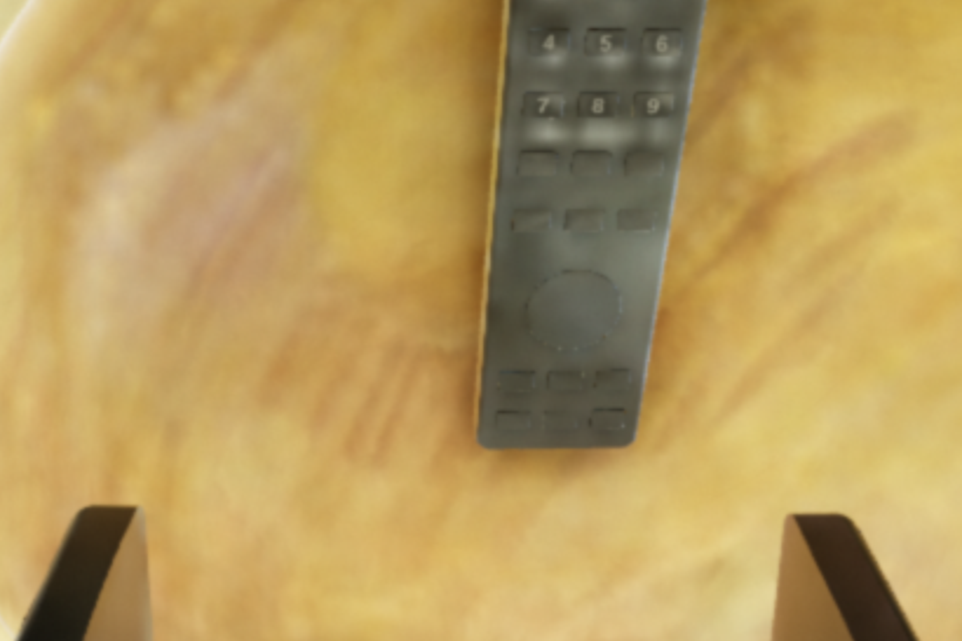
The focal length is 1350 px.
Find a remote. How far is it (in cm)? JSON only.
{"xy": [580, 329], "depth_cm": 33.8}
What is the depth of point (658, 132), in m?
0.309
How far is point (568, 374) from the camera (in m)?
0.346
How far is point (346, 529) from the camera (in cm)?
35.7
